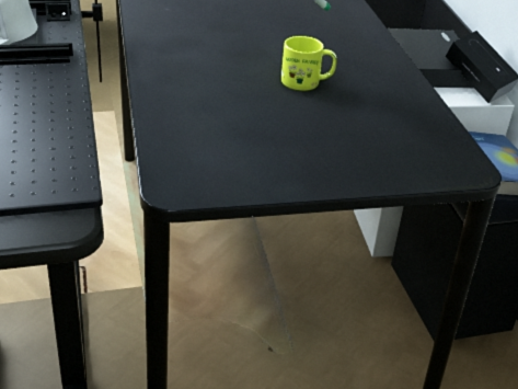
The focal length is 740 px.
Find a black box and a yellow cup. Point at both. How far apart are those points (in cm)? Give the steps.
Black box: pixel (488, 63), depth ≈ 209.4 cm
Yellow cup: pixel (306, 64), depth ≈ 161.8 cm
Difference across the image ≈ 52.1 cm
Depth difference = 209.4 - 161.8 = 47.6 cm
Straight-line distance = sqrt(difference across the image^2 + depth difference^2) = sqrt(52.1^2 + 47.6^2) = 70.6 cm
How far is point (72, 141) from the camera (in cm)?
118.3
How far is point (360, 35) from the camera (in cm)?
194.2
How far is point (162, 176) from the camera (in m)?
1.339
